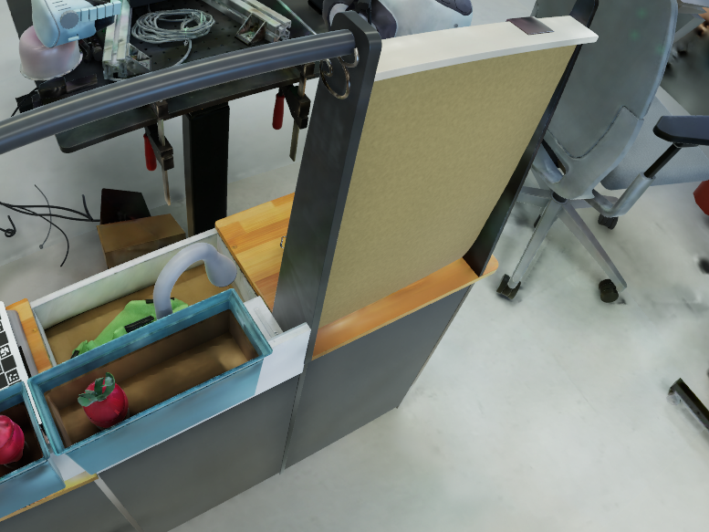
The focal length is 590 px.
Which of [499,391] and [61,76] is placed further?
[499,391]

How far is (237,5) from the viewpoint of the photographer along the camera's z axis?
1025 mm

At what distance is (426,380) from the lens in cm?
149.2

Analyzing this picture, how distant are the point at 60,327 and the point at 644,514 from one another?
1.457m

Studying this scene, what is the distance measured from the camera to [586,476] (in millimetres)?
1397

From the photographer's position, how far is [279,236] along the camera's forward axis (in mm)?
951

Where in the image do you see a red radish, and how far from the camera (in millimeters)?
(8, 438), 526 millimeters

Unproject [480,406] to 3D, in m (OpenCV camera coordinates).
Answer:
(0.325, 0.361, 1.472)

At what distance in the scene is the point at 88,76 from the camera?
91.3 cm

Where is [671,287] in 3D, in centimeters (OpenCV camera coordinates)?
(111.0, 6.2, 187.3)

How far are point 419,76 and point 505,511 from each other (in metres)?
1.133

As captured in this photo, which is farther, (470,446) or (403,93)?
(470,446)

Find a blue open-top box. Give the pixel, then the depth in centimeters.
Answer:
(199, 340), 69.1 centimeters

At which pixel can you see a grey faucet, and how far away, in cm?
(220, 266), 69.8 cm

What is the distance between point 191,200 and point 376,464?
733 mm

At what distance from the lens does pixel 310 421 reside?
1.082m

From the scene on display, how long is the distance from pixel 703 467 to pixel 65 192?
6.848ft

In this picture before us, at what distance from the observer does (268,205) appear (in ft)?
3.236

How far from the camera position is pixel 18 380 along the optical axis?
26.97 inches

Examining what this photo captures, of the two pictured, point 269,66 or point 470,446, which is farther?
point 470,446

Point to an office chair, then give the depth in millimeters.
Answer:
[610, 125], 1222 millimeters
